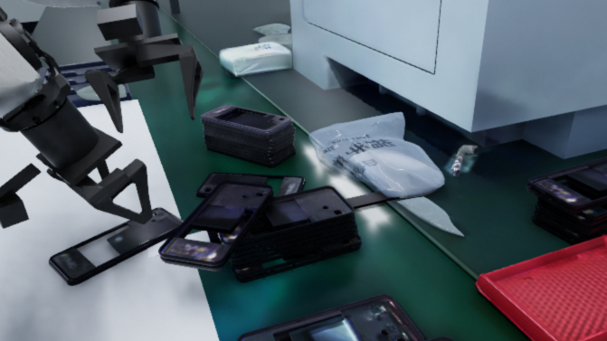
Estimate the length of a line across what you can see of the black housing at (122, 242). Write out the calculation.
Actual size ≈ 15.9 cm
Opposite edges: (57, 273), (178, 217)
Size in the image = √((178 - 57)² + (273 - 217)²) = 133 px
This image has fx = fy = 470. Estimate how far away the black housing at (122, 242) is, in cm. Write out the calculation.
Depth = focal length × actual size / size in the image = 470 × 15.9 / 133 = 56.2 cm
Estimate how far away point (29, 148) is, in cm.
89.4
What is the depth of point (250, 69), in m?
1.27
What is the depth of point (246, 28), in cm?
188.7
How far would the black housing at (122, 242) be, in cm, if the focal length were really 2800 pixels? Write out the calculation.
Depth = focal length × actual size / size in the image = 2800 × 15.9 / 133 = 334.7 cm
